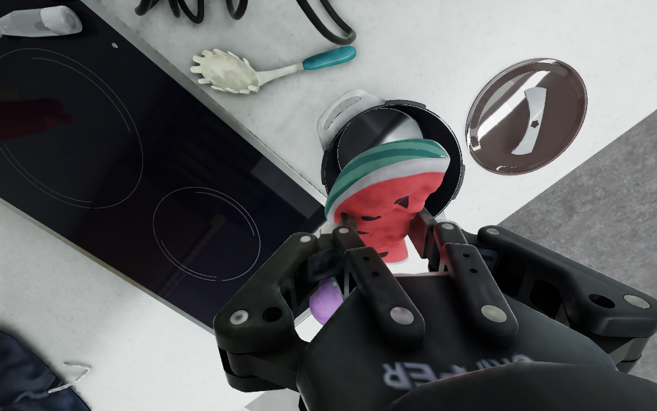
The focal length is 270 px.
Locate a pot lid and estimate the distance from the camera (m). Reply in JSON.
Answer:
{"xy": [531, 114], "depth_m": 0.251}

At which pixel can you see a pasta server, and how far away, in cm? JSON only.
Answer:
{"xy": [228, 72], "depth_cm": 26.8}

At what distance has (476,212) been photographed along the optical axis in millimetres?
317

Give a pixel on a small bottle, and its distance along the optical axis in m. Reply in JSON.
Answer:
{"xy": [40, 18], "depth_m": 0.240}

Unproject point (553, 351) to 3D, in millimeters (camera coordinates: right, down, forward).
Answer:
(59, 38, 70)

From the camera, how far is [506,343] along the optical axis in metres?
0.07

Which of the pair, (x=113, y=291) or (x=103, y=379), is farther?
(x=103, y=379)

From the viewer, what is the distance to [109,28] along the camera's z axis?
258mm

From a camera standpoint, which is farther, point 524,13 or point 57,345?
point 57,345

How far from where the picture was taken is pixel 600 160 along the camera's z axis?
1126 mm

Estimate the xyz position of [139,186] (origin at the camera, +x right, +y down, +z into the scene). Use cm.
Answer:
(-23.1, -2.3, 32.6)

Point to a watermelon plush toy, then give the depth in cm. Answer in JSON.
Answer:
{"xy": [407, 182], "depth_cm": 11.9}

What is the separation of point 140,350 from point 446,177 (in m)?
0.56

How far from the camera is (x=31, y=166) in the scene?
32.3 centimetres

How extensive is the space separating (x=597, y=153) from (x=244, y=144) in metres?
1.48

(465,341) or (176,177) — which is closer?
(465,341)

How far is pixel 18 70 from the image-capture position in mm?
279

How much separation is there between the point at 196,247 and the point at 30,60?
25.7 centimetres

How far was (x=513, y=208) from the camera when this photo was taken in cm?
31.2

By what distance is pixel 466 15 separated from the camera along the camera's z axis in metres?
0.24

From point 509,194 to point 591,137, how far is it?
3.60 inches
